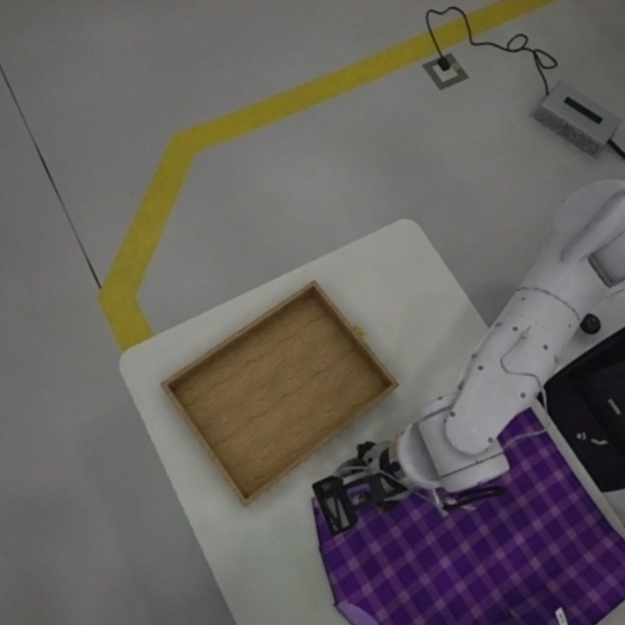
3D dist point [164, 287] to point [479, 39]: 1.45 m
Distance (point [528, 495], the box @ [297, 353]): 0.44 m
deeper of the box @ [297, 353] and point [100, 522]: point [100, 522]
depth of point [528, 495]: 0.84 m
farther from camera (point [37, 444] vs point [521, 338]): point [37, 444]
lens-to-point [618, 418] distance: 1.29 m
point [618, 418] ↔ point [100, 522] distance: 1.34 m
point [479, 39] z distance from camera: 1.93 m
